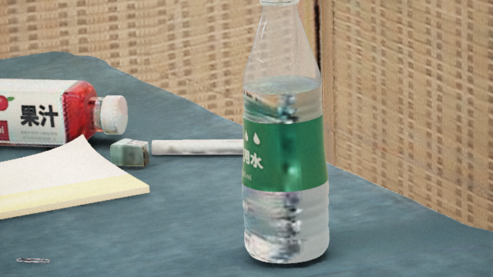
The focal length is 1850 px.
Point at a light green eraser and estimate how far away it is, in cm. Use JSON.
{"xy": [129, 147], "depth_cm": 174.8}
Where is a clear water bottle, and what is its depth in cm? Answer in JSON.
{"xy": [269, 129], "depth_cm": 143.3}
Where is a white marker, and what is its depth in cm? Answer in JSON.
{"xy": [174, 147], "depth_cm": 177.9}
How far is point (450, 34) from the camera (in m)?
2.17
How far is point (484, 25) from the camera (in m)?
2.11
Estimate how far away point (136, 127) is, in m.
1.89
